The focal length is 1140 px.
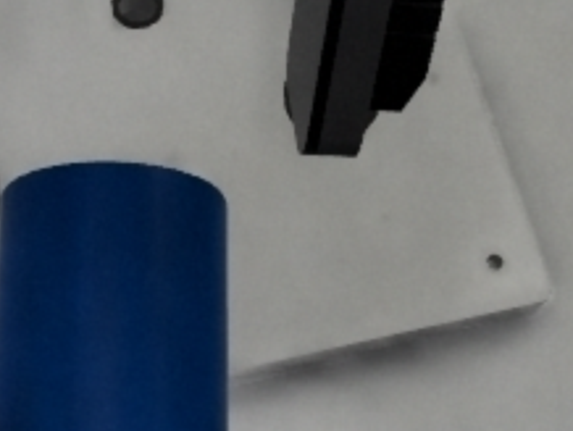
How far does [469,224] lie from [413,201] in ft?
0.042

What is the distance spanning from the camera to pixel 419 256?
249 mm

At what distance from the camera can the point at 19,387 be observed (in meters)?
0.142

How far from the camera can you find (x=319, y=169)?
9.93 inches

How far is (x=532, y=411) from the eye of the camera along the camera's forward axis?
25.0 centimetres

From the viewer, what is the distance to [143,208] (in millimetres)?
149

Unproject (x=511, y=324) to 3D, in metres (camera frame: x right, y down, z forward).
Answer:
(0.048, 0.023, 0.256)

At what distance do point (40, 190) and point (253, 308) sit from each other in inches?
3.77

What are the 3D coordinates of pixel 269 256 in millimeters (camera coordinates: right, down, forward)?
(-4, 9, 244)

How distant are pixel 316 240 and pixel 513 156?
0.178 ft

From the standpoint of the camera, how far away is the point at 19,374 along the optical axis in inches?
5.63

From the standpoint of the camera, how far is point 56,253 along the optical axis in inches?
5.75

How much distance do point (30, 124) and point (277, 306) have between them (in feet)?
0.219

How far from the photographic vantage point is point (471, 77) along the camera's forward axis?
265 mm
